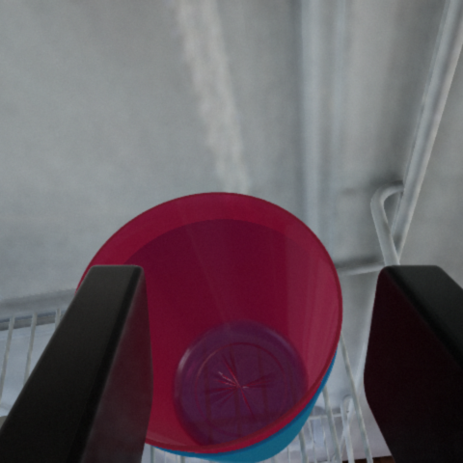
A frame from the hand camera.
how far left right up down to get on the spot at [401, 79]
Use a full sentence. Getting the TCP in line with the spot at [401, 79] takes 5 cm to the right and 3 cm up.
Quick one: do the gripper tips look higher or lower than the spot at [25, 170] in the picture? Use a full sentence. The gripper tips are lower in the picture.
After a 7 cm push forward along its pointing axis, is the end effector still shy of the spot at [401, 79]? yes
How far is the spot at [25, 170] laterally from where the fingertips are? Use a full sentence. The horizontal offset in the image from the tool tip to the spot at [25, 170] is 8 cm to the left.
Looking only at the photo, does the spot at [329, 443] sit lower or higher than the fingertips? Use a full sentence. The spot at [329, 443] is lower in the photo.
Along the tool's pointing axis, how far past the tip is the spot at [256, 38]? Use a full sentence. The approach depth from the fingertips to the spot at [256, 38] is about 10 cm.
